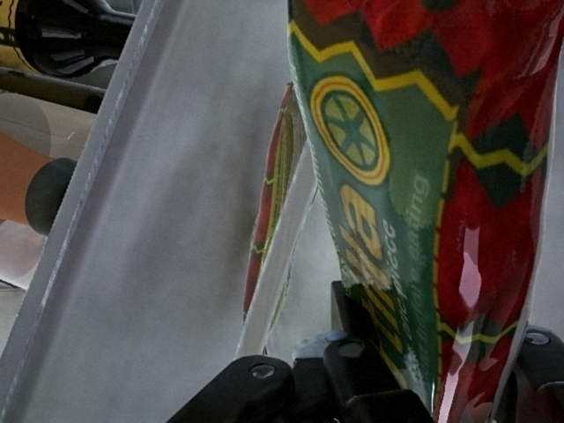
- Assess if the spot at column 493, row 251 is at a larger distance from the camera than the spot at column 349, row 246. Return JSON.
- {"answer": false}
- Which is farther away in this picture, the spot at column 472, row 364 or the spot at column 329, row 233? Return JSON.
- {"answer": "spot at column 329, row 233"}
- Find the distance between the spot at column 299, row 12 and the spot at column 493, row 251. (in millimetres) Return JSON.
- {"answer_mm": 50}
